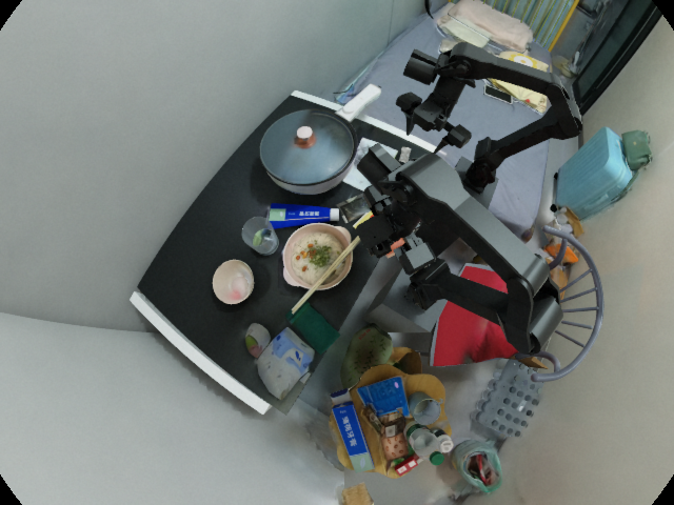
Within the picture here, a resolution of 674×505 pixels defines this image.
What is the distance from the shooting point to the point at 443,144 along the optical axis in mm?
574

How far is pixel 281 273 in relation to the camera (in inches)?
26.65

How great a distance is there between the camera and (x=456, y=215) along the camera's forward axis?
305 mm

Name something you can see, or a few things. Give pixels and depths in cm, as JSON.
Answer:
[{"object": "blue toothpaste tube", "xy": [300, 216], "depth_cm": 69.6}, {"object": "dark green flat rectangle", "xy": [322, 329], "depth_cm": 63.2}, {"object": "brown snack bag", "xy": [388, 432], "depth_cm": 66.9}, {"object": "glass pot lid", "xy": [329, 144], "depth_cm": 62.9}, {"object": "light blue suitcase", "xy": [581, 181], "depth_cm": 116.3}, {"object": "long blue carton", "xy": [350, 420], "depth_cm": 66.3}]

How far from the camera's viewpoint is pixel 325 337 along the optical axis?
62.7 cm

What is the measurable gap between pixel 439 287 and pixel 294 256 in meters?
0.341

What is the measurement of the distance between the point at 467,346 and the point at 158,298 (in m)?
1.023

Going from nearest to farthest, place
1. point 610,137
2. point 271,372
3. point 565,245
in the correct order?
point 271,372 → point 565,245 → point 610,137

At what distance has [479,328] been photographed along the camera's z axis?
911 millimetres

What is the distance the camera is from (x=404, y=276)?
669 mm

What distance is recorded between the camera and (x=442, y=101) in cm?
49.4

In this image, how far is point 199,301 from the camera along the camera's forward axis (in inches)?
25.98

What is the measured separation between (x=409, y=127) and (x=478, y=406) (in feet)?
4.537

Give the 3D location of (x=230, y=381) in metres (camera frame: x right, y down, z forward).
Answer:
(-0.263, 0.318, 0.601)

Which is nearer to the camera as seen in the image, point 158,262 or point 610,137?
point 158,262

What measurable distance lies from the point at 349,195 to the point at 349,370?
0.629 metres

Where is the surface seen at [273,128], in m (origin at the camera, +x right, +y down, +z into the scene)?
(-0.165, -0.321, 0.661)

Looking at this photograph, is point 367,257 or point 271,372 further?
point 367,257
